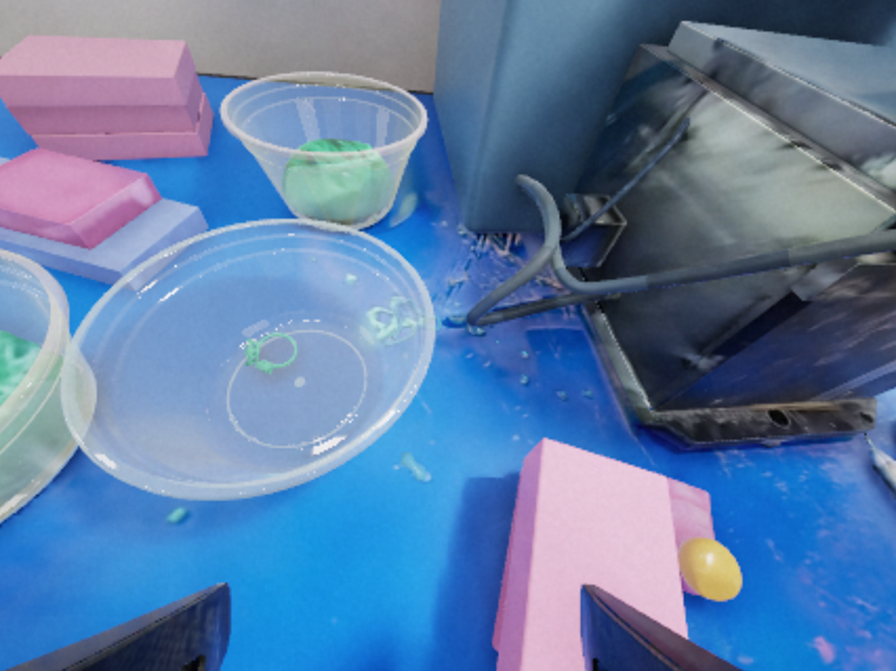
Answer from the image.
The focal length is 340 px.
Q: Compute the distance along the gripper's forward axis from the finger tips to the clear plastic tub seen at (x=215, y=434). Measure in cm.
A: The forward offset of the clear plastic tub seen at (x=215, y=434) from the gripper's fingertips along the tool axis is 9.3cm.
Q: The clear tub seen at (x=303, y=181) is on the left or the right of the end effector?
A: To reach the clear tub seen at (x=303, y=181), the hand has to go left.
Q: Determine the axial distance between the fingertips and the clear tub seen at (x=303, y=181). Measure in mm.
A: The along-axis distance from the fingertips to the clear tub seen at (x=303, y=181) works out to 145mm.
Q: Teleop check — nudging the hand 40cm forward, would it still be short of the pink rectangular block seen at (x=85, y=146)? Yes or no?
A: no
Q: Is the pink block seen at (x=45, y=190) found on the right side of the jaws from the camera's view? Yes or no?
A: no
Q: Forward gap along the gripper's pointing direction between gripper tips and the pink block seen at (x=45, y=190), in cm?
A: Ignoring sideways offset, the pink block seen at (x=45, y=190) is ahead of the fingertips along the gripper's axis by 13.3cm.
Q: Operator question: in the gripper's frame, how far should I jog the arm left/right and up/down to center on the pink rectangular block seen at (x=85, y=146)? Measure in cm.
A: The alignment correction needed for the pink rectangular block seen at (x=85, y=146) in the gripper frame is 28.4cm to the left and 21.4cm up.
